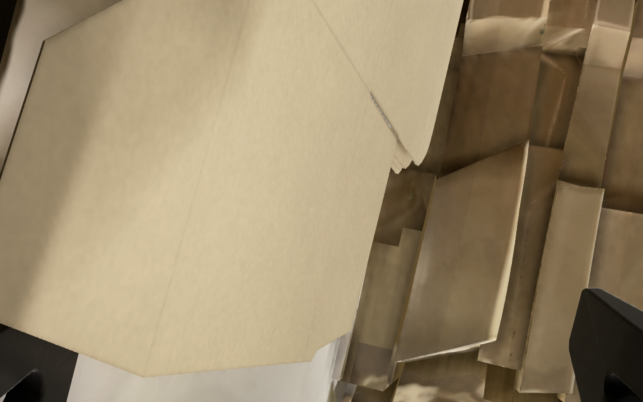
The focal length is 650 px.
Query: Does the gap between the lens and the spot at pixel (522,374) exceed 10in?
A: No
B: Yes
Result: B
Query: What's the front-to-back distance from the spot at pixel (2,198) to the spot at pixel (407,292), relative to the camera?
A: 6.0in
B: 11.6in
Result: B
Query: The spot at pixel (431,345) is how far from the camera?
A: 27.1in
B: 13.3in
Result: B
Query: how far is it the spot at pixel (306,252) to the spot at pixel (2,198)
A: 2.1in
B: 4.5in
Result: B
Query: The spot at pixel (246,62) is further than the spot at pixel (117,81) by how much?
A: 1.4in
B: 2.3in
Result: A
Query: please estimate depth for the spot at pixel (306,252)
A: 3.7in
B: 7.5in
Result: B
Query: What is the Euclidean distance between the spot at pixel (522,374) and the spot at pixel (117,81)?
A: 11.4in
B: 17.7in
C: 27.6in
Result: A
